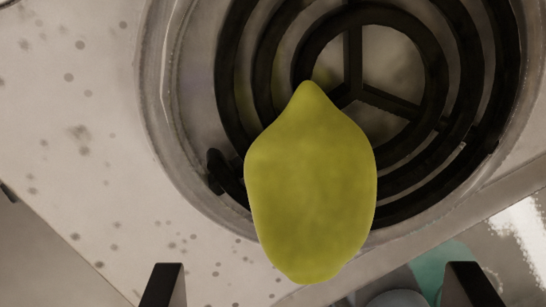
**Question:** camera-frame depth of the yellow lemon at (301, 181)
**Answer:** About 15.1 cm.

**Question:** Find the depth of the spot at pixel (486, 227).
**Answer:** About 32.2 cm.

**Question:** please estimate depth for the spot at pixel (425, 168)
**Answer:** About 19.3 cm.

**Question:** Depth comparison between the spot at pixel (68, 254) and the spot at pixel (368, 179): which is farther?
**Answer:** The spot at pixel (68, 254).

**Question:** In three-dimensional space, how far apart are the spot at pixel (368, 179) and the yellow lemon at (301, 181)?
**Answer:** About 2.0 cm.

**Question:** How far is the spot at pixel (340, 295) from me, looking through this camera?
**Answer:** About 23.7 cm.

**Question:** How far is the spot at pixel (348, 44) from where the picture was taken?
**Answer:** About 17.4 cm.

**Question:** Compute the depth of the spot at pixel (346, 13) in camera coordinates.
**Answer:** About 16.4 cm.

